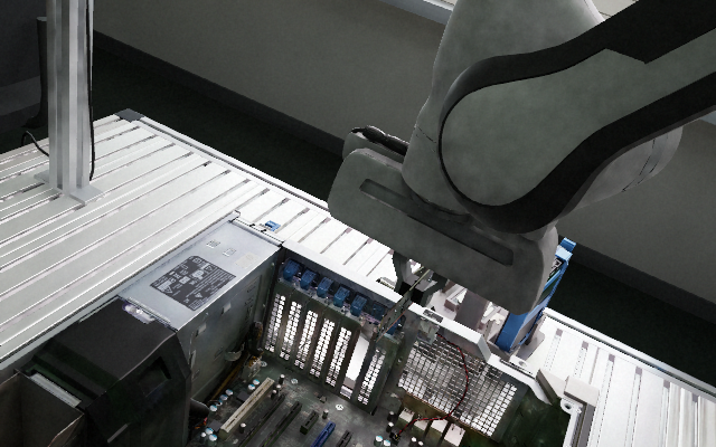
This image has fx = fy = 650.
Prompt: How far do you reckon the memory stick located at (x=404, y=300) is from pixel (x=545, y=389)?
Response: That's roughly 164 millimeters.

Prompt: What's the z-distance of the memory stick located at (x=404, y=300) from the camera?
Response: The camera is 573 millimeters from the memory stick located at (x=404, y=300).

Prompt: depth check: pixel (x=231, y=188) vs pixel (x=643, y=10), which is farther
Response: The more distant is pixel (x=231, y=188).

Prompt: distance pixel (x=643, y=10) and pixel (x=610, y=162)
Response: It's about 74 millimeters.

